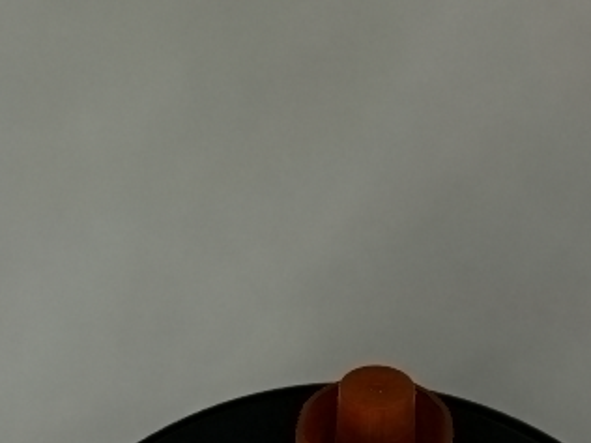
I want to know how far the spot at (432,318) is from the camera.
(A) 5.3 inches
(B) 2.4 inches
(C) 1.1 inches
(D) 11.6 inches
(D) 11.6 inches
The spot at (232,415) and the spot at (440,55): which one is nearer to the camera?
(A) the spot at (440,55)
(B) the spot at (232,415)
(B) the spot at (232,415)
Taking depth into account, what's the distance between the spot at (440,55) and the spot at (535,227)?
(A) 1.1 inches
(B) 1.7 inches
(B) 1.7 inches
